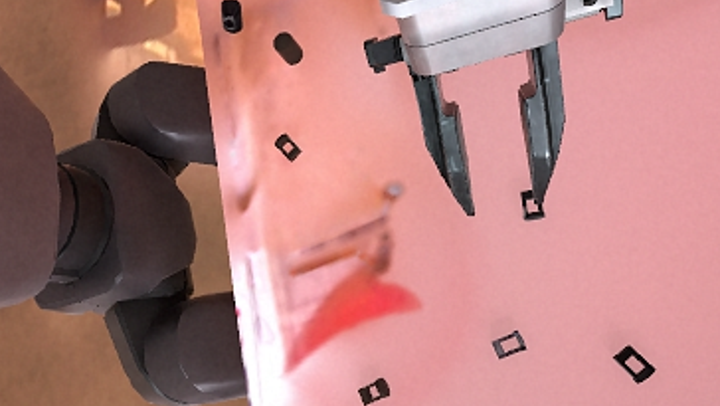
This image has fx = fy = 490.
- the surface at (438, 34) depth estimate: 14 centimetres
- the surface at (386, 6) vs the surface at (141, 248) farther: The surface at (141, 248)
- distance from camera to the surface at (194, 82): 47 centimetres
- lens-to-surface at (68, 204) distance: 33 centimetres
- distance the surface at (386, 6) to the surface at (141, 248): 31 centimetres
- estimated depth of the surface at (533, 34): 14 centimetres
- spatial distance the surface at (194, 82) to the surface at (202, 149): 6 centimetres
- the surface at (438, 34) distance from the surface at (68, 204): 30 centimetres
